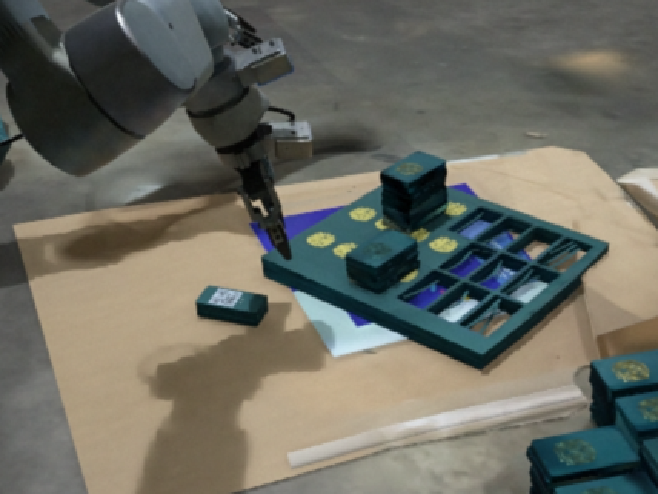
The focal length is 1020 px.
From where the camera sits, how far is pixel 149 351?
1221mm

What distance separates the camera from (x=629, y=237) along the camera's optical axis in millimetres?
1410

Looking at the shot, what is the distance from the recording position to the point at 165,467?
3.440 feet

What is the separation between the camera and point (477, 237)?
1388mm

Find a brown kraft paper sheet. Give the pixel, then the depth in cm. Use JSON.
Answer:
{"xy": [176, 374], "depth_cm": 118.2}

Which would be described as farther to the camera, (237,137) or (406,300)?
(406,300)

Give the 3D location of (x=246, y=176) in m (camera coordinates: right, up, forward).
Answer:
(-0.093, 0.080, 1.151)

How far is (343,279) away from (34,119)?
0.65 m

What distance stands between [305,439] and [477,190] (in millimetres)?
614

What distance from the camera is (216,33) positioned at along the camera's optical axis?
1.05 metres

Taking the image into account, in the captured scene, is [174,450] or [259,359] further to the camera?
[259,359]

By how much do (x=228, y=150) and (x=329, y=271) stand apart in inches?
10.00

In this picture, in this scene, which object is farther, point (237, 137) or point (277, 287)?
point (277, 287)

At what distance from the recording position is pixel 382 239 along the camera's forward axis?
4.316 feet

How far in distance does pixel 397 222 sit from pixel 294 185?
9.47 inches

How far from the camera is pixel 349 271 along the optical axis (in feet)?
4.23

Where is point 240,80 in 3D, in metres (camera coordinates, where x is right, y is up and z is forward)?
(-0.095, 0.179, 1.107)

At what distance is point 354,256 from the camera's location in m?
1.28
